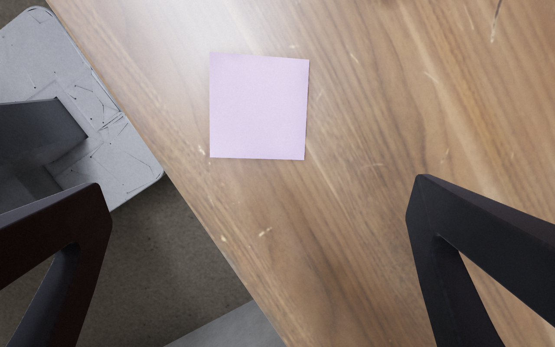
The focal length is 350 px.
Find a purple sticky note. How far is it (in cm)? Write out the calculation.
Position in the image: (259, 95)
Opposite edges: (256, 158), (259, 55)
Size in the image = √((259 − 256)² + (158 − 55)²) = 103 px
Real size ≈ 7.7 cm
Depth = focal length × real size / size in the image = 350 × 7.7 / 103 = 26.2 cm
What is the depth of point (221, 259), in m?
1.26
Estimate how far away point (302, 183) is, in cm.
28.6
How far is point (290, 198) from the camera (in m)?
0.29
